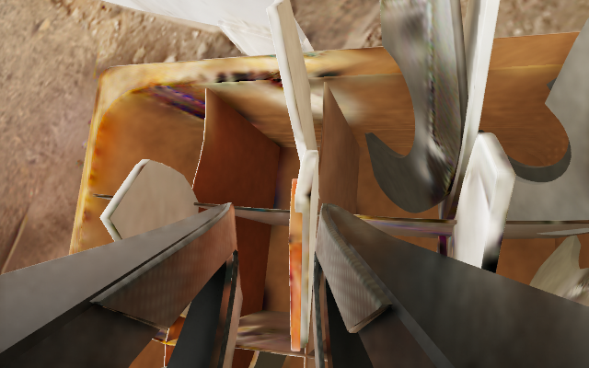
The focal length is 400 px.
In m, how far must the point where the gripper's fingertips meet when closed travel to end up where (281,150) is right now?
0.195

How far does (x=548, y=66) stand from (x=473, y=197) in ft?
0.233

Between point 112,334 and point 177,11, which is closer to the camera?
point 112,334

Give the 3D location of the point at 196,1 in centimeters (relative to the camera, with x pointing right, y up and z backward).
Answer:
(-6.5, 12.1, -26.3)

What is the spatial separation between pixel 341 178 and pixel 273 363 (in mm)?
119

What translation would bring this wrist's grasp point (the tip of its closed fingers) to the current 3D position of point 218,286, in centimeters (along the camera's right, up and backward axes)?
(-1.1, -1.1, 1.1)

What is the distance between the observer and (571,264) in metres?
0.175

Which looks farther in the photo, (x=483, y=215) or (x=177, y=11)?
(x=177, y=11)

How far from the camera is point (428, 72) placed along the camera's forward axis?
0.448ft

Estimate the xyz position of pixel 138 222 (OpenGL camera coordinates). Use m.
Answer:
(-0.052, -0.013, -0.132)

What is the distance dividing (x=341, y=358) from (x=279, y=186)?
212mm

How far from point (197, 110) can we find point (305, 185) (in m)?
0.139

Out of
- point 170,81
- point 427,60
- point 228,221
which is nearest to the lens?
point 228,221

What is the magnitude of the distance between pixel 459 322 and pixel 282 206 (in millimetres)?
249

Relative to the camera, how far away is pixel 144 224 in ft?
0.446

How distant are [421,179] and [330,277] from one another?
0.452 ft

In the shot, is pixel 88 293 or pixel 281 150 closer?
pixel 88 293

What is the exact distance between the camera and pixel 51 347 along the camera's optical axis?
0.028 meters

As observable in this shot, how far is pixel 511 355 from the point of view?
0.080ft

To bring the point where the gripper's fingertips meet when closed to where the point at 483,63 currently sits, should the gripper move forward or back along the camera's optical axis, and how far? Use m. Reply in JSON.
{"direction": "forward", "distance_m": 0.018}

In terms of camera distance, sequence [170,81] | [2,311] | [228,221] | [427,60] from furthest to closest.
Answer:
[170,81], [427,60], [228,221], [2,311]

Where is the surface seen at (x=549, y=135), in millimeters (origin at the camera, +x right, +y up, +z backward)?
(131, 25, -204)

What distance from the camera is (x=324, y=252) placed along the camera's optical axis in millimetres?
70

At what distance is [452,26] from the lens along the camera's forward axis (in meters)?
0.113

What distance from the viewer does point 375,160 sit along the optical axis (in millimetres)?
241

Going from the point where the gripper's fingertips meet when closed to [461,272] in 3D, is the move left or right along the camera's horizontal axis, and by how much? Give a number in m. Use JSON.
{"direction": "right", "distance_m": 0.022}

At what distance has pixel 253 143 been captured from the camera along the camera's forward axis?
0.795 feet
